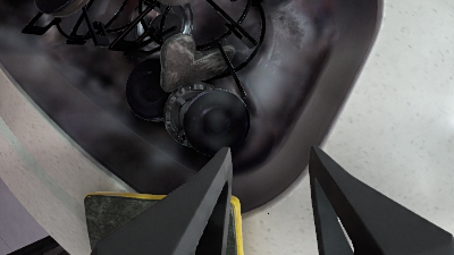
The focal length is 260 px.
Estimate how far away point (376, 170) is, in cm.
17.0
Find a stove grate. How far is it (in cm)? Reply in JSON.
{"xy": [34, 30], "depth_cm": 25.2}
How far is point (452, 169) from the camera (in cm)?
16.9
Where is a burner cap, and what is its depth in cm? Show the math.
Position in the image: (228, 127)
Opposite edges: (183, 122), (250, 122)
Apparent span = 250 − 183 = 67 px
Physical span ≈ 7.5 cm
Depth = focal length × physical span ÷ apparent span = 260 × 7.5 ÷ 67 = 29.1 cm
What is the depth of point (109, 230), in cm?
14.3
